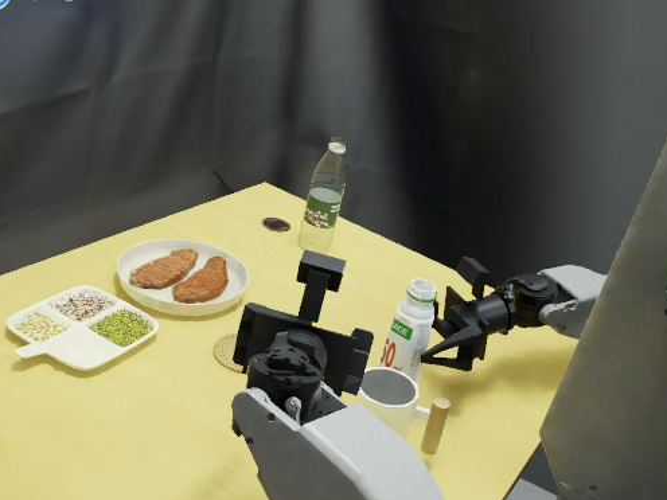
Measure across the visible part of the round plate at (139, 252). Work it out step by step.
True span ≈ 21.1 cm
Opposite edges: (118, 277), (248, 277)
Span in pixels = 248 - 118 = 130 px
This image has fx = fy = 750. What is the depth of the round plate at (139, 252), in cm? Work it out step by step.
Distance from the camera = focal length * true span / span in pixels = 750 * 21.1 / 130 = 121.7 cm
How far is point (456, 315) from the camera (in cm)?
105.3
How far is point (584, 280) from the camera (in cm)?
116.1
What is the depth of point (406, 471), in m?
0.578
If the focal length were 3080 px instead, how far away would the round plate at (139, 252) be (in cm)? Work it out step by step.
Distance from the camera = focal length * true span / span in pixels = 3080 * 21.1 / 130 = 499.9 cm
